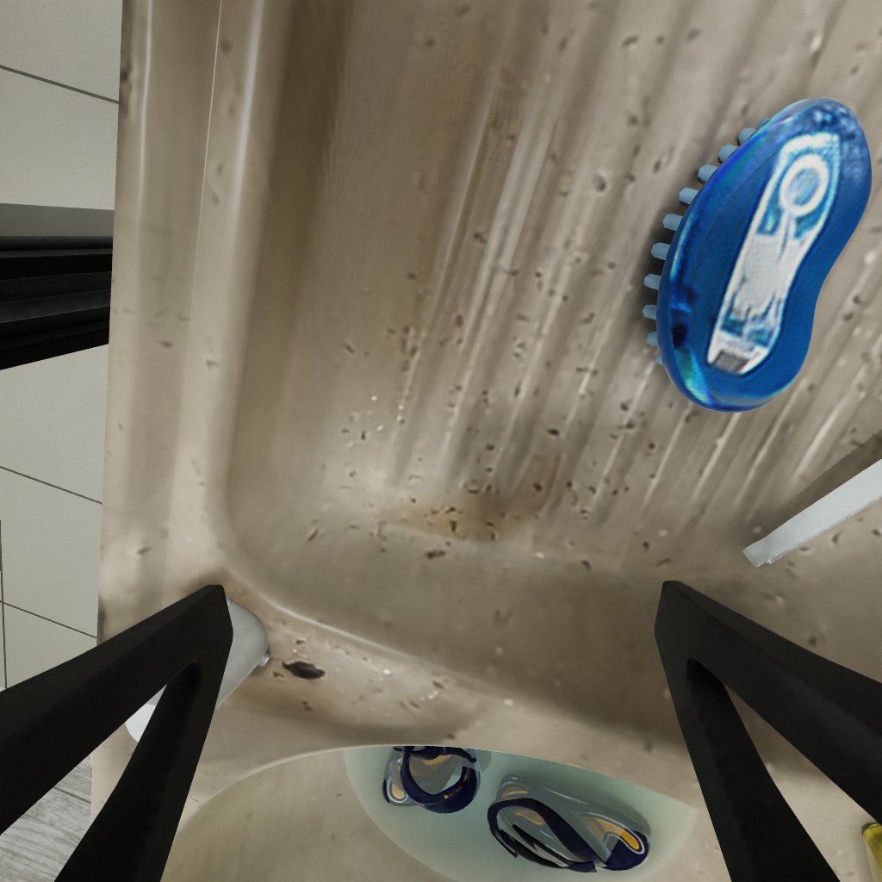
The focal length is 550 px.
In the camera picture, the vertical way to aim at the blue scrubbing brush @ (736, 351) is up.
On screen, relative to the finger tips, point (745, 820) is lower.
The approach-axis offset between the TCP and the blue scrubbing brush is 11 centimetres.
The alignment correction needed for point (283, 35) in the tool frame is 5 centimetres to the left and 12 centimetres up.
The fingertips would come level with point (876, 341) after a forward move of 16 centimetres.
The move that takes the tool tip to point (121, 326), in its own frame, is 11 centimetres to the left, 3 centimetres up and 10 centimetres forward.
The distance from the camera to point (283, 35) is 16 centimetres.
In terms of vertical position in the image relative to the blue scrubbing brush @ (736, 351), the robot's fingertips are further down.
